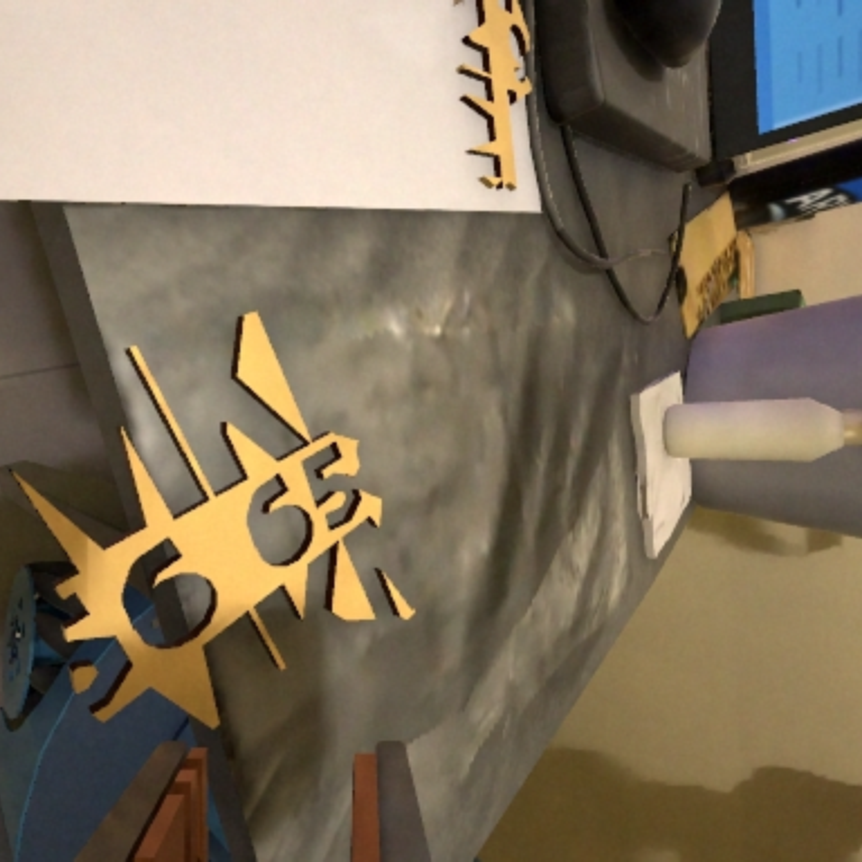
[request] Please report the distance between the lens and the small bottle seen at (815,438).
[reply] 0.253 m.
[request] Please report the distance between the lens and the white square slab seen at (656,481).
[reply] 0.294 m.
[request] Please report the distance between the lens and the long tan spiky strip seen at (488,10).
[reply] 0.160 m.
